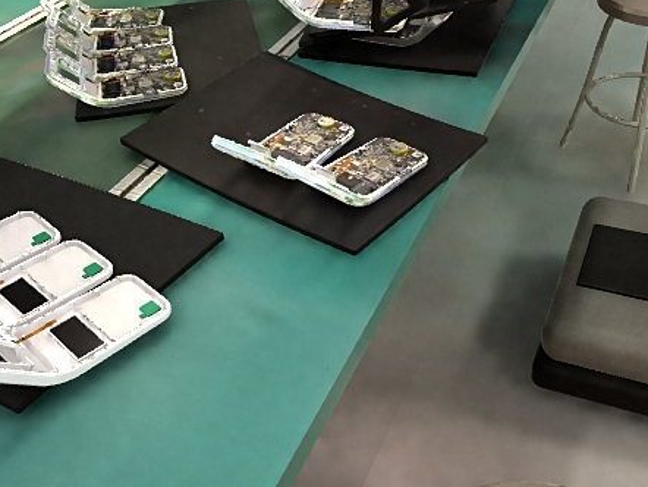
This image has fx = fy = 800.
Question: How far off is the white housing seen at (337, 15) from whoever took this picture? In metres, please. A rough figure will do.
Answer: Roughly 0.9 meters.

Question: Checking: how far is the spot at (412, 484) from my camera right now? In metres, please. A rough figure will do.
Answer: Roughly 1.4 meters.

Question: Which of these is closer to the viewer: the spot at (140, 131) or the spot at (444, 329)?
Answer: The spot at (140, 131).

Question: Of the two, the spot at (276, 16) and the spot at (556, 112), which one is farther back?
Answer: The spot at (556, 112).

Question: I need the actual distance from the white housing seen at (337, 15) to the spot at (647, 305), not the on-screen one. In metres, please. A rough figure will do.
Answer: Roughly 0.8 meters.

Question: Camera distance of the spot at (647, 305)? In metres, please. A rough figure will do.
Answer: Roughly 1.4 meters.

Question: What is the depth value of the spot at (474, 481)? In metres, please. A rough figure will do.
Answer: Roughly 1.4 meters.

